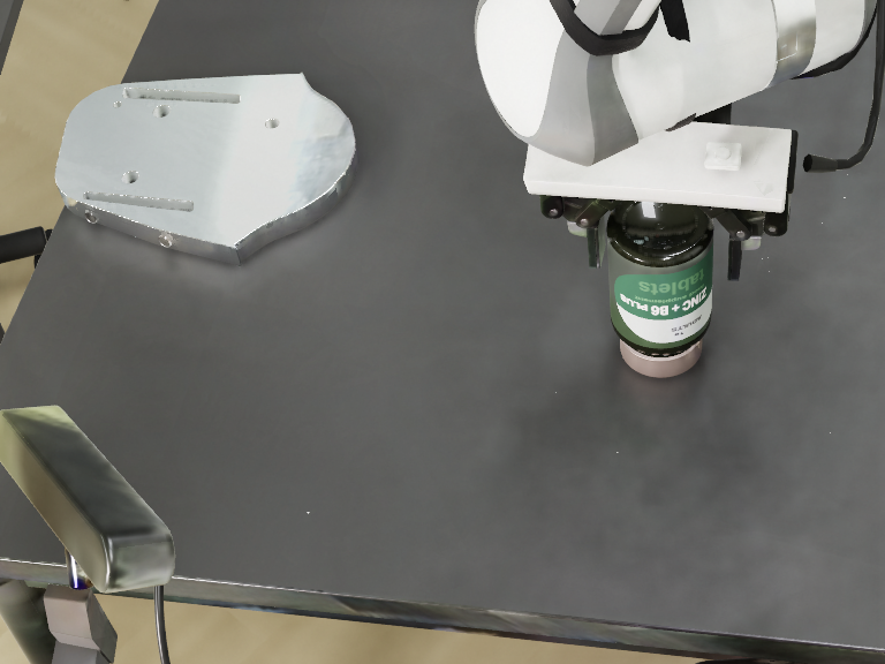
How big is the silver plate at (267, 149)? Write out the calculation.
Real size ≈ 22.6 cm
Opposite edges: (55, 179), (358, 165)
Apparent size = √((358 - 55)² + (179 - 165)²) = 303 px
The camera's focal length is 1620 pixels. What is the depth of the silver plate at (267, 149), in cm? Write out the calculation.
Depth = focal length · real size / apparent size = 1620 · 22.6 / 303 = 120.8 cm
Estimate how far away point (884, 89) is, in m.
1.19
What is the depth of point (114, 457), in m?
1.05
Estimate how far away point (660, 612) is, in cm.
92.9
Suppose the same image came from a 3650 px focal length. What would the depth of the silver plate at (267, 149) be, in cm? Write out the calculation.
Depth = focal length · real size / apparent size = 3650 · 22.6 / 303 = 272.2 cm
